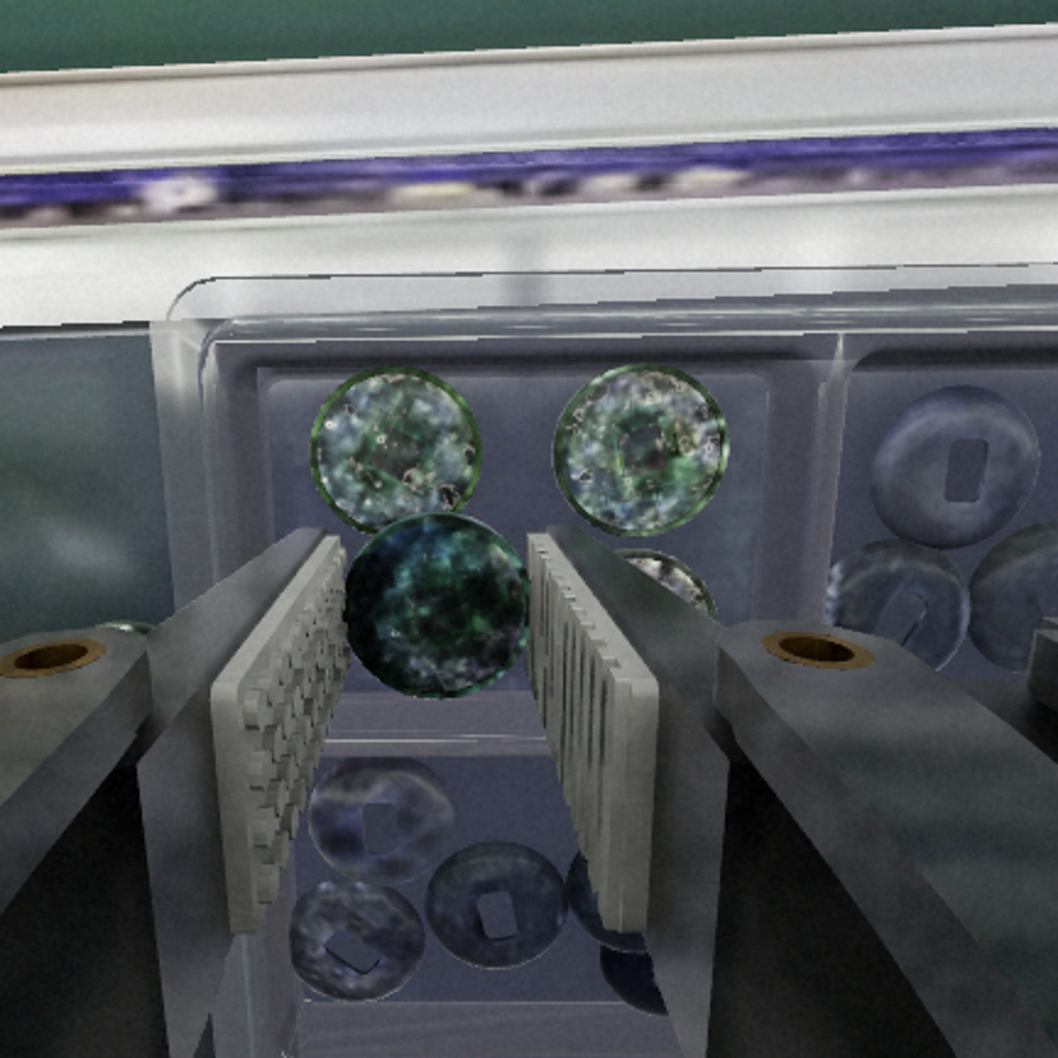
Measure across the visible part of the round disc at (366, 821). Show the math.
Actual size ≈ 2.8 cm
Edges: (309, 821), (455, 821)
Apparent size = 455 − 309 = 146 px
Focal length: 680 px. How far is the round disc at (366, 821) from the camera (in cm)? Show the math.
Distance = focal length × actual size / apparent size = 680 × 2.8 / 146 = 13.0 cm
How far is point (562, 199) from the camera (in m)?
0.114
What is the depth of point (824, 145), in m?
0.112
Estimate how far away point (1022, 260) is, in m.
0.111
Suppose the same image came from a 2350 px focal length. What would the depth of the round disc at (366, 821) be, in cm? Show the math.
Distance = focal length × actual size / apparent size = 2350 × 2.8 / 146 = 45.1 cm
